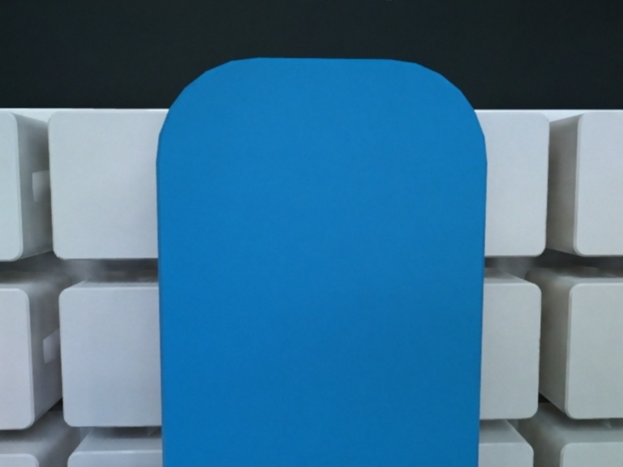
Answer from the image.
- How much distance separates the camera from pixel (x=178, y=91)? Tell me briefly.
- Its depth is about 14.0 cm.
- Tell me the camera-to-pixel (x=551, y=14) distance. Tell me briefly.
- Close to 14.1 cm.
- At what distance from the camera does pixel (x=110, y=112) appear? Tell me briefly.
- Close to 9.8 cm.
